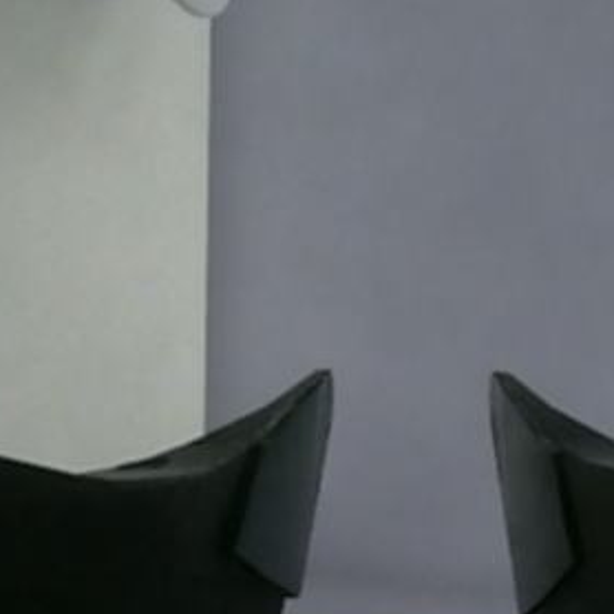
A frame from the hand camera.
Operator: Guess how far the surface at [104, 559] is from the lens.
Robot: 55 millimeters
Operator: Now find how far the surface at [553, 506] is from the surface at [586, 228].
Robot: 415 millimeters
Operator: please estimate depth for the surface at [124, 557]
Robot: 58 millimeters
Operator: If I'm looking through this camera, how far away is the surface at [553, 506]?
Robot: 69 millimeters
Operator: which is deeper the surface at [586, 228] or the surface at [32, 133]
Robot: The surface at [586, 228]
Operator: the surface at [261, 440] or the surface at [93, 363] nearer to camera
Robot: The surface at [261, 440]
